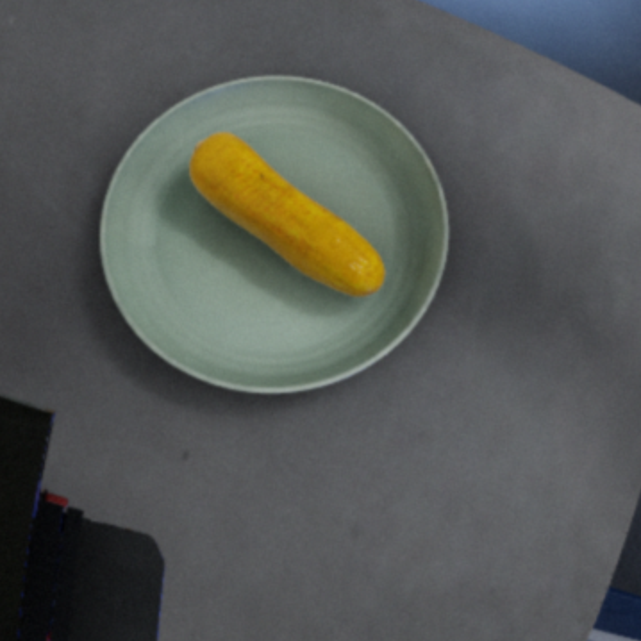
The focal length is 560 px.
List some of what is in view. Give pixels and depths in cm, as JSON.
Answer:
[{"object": "yellow corn", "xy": [356, 266], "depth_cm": 28.3}]

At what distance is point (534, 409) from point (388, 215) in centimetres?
14.3

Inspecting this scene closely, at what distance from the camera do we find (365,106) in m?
0.33

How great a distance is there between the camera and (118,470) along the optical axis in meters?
0.29

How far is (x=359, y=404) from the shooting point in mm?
301

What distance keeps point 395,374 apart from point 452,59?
0.24 m

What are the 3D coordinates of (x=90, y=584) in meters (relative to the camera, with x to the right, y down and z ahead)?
(-0.044, 0.052, 0.095)

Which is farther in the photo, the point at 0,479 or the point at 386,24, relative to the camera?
the point at 386,24

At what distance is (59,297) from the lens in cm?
31.2

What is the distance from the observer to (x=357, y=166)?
33.8cm

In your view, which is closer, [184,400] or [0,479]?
[0,479]

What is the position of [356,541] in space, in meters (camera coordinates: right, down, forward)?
(0.015, 0.117, 0.281)

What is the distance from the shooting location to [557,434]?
0.975 feet

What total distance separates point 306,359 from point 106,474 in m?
0.13

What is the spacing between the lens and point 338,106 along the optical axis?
335mm

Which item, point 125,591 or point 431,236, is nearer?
point 125,591

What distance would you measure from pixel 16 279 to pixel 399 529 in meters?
0.26

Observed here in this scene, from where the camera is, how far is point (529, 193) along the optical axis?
1.119 ft
